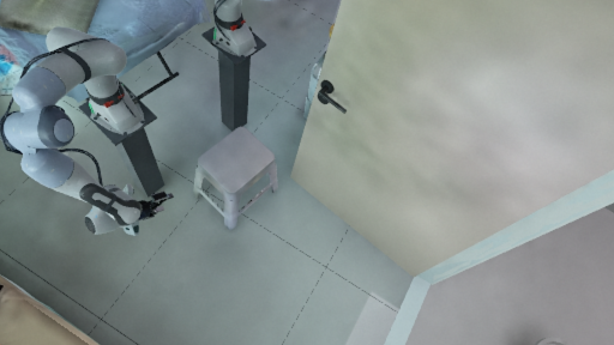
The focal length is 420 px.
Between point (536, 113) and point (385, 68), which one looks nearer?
point (536, 113)

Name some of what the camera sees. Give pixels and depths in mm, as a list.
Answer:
- seat cushion (36, 5): 1805 mm
- stool (230, 173): 2005 mm

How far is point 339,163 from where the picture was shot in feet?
6.562

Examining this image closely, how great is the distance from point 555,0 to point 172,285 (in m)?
1.996

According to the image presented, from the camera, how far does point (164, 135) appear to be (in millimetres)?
2493

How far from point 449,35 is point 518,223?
2.585 ft

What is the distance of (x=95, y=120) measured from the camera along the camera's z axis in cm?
165.4

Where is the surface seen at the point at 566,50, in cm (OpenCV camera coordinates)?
(61.2, -28.7, 95.6)

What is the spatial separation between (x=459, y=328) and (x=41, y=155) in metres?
2.115

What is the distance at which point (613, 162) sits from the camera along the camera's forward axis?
3.530 ft

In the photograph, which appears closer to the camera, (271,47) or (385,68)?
(385,68)

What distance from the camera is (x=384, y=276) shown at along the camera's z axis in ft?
7.660

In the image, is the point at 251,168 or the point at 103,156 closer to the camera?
the point at 251,168

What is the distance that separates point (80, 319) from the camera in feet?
6.631

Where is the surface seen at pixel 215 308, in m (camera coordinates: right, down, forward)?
(-0.459, 0.682, 2.130)

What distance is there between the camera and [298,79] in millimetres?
2827

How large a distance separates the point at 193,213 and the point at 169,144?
46.2 centimetres

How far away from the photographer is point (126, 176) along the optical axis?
2351 mm
